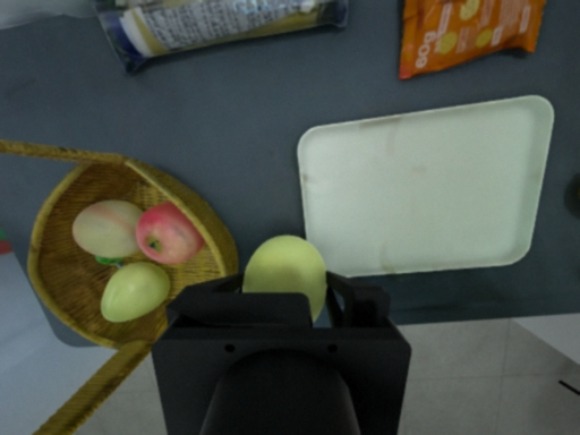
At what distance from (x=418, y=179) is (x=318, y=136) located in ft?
0.497

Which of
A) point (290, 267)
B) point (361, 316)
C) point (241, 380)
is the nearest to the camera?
point (241, 380)

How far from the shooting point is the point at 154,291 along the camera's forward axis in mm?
276

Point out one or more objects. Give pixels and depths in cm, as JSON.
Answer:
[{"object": "green mango", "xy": [135, 297], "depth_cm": 25.9}, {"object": "peach", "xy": [96, 221], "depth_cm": 23.0}, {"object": "white tray", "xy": [374, 202], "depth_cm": 27.1}]

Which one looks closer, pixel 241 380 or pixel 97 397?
pixel 241 380

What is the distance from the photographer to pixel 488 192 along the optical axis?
0.258 m

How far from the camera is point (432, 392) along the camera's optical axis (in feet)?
4.114

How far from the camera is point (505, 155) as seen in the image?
0.810 feet

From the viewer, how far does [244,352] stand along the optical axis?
0.073 meters

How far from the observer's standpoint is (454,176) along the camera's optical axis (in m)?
0.256

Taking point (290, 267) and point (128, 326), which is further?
point (128, 326)

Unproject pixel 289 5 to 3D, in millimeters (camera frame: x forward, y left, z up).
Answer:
(198, 1, 225)

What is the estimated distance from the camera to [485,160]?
0.819 ft

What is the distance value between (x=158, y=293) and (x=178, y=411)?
0.833 ft

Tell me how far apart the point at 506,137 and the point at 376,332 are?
334 mm

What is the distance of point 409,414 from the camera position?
1308 millimetres

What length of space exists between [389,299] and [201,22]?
319 mm

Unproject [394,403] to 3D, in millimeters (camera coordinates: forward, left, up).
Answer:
(79, -44, -79)
